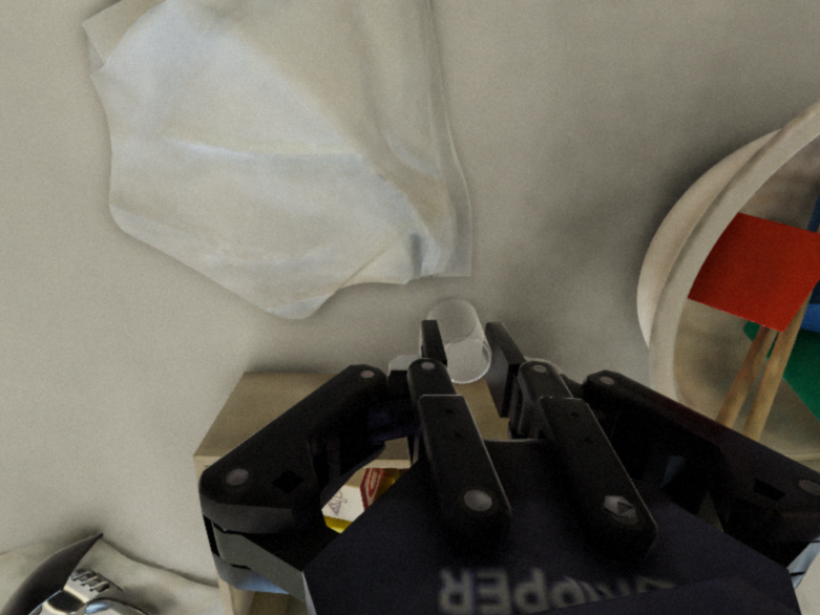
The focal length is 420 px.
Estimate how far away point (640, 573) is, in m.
0.069
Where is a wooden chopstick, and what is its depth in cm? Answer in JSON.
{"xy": [761, 338], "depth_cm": 16.6}
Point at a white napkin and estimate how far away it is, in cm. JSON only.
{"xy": [349, 179], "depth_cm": 16.0}
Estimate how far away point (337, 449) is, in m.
0.108
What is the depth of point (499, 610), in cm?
6.3
